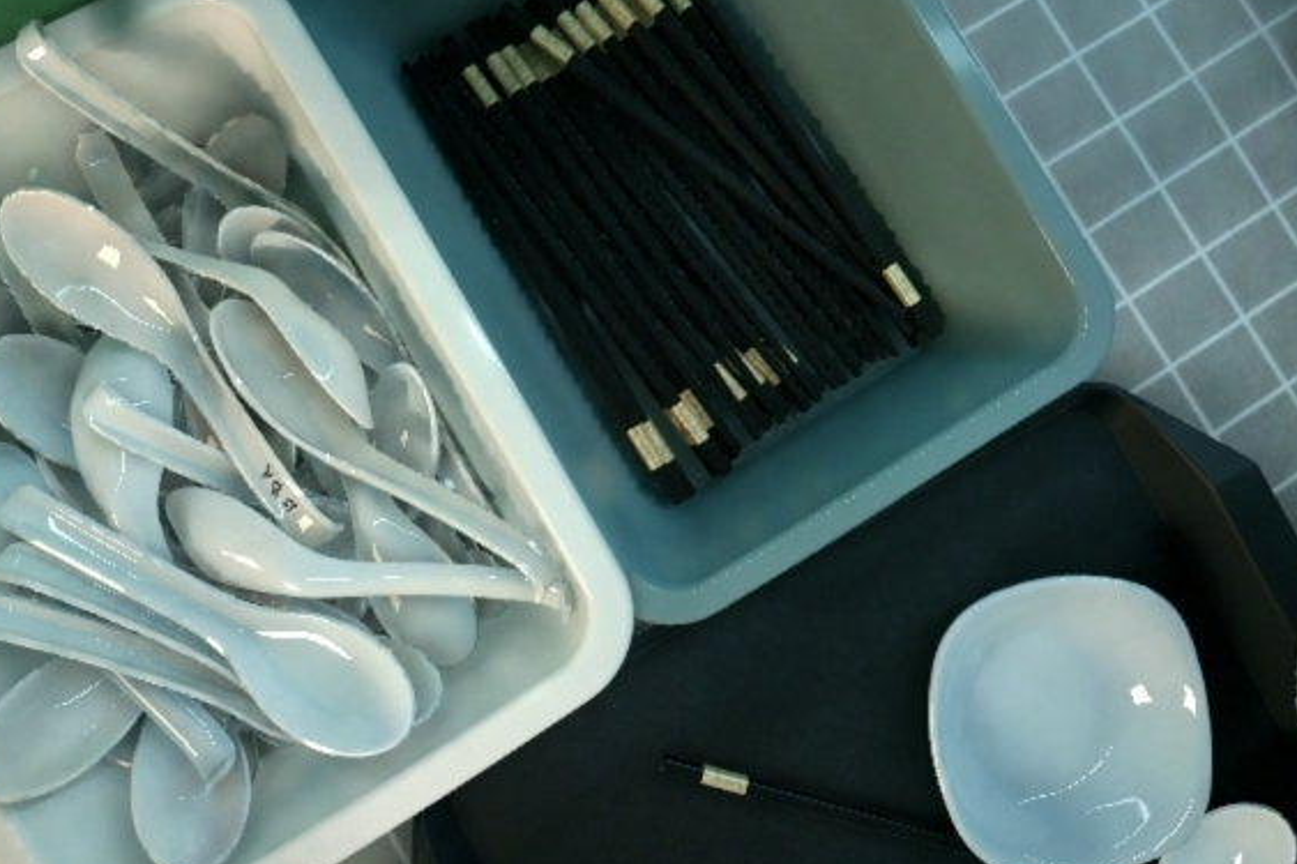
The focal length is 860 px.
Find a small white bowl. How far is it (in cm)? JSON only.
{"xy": [1104, 703], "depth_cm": 40.3}
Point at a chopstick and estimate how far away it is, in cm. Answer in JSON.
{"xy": [625, 309], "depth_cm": 39.8}
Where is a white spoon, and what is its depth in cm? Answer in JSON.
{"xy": [1245, 842], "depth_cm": 38.8}
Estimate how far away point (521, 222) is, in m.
0.40
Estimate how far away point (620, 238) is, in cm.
39.7
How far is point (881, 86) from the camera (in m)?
0.37
